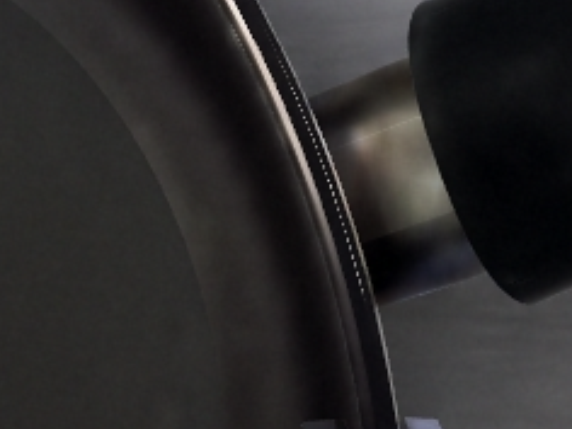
Which would the camera see as farther away: the spot at pixel (466, 255) or the spot at pixel (66, 20)?
Options: the spot at pixel (466, 255) | the spot at pixel (66, 20)
the spot at pixel (66, 20)
How far from the camera would you say the spot at pixel (270, 250) is?
Options: 20.2 centimetres | 37.7 centimetres | 70.2 centimetres | 130.8 centimetres
20.2 centimetres
What's the camera's distance to the spot at pixel (452, 422)?
Options: 23.2 centimetres | 11.6 centimetres
23.2 centimetres
Checking: how far is the spot at pixel (100, 59) from my camera right now?
Options: 10.2 centimetres | 21.6 centimetres
21.6 centimetres
what is distance of the spot at pixel (107, 364) to the camera
Options: 22.1 centimetres | 45.6 centimetres | 194.2 centimetres | 94.1 centimetres
22.1 centimetres
